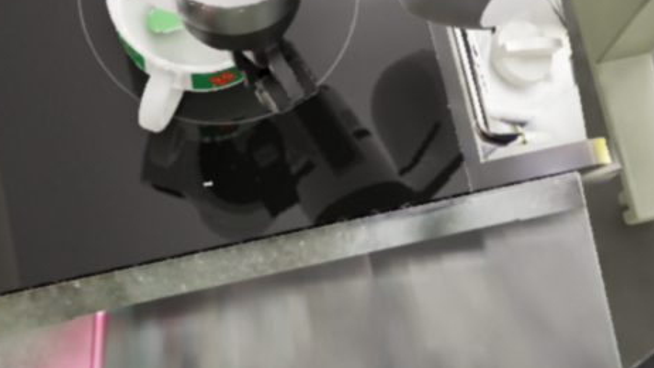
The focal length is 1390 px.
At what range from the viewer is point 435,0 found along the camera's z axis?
0.631 metres

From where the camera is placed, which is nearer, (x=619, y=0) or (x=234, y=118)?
(x=234, y=118)

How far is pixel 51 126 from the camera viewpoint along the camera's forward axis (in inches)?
38.79

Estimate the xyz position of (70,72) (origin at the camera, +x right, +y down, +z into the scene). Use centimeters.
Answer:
(-18.4, -7.9, 99.4)

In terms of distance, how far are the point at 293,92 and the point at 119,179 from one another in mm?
209

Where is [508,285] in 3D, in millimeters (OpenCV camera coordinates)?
(129, 72, 984)

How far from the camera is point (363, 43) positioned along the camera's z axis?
1010mm

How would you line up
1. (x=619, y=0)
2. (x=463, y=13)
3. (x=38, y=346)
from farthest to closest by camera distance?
(x=619, y=0) → (x=38, y=346) → (x=463, y=13)

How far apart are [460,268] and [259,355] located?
0.155 meters

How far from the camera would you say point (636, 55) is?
188.2 cm

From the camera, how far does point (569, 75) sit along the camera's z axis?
1.056 meters

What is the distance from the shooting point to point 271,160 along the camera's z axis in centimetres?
98.8

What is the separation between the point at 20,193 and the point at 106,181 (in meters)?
0.060

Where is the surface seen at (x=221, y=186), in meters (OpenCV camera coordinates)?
(-0.075, 0.002, 0.982)

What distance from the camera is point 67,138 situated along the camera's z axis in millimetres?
984

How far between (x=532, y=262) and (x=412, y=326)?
98 mm

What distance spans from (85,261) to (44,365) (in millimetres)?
77

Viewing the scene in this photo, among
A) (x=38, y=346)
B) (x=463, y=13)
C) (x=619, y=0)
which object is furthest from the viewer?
(x=619, y=0)

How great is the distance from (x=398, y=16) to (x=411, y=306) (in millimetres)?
213

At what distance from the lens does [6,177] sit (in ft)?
3.201

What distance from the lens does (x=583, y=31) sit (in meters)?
1.897

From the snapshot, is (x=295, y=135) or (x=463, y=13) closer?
(x=463, y=13)
